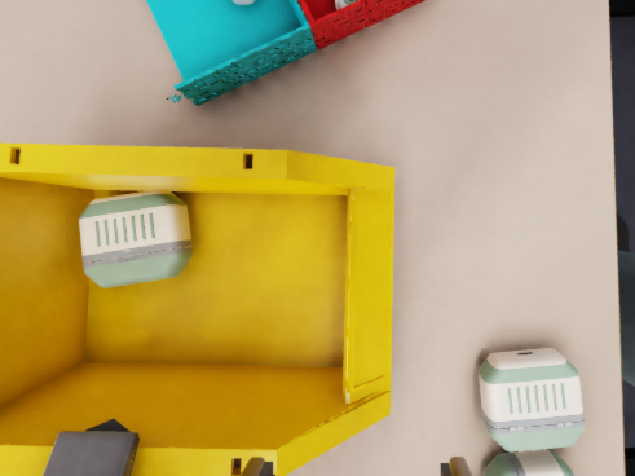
Of pixel (89, 344) and the closed case at (538, 411), the one with the larger depth is pixel (89, 344).
In camera coordinates, pixel (519, 18) has a depth of twenty centimetres.
The estimated depth of pixel (360, 325) from the camera is nineteen centimetres.
The distance separating the closed case at (538, 411) and pixel (238, 104) is roughly twenty-two centimetres.
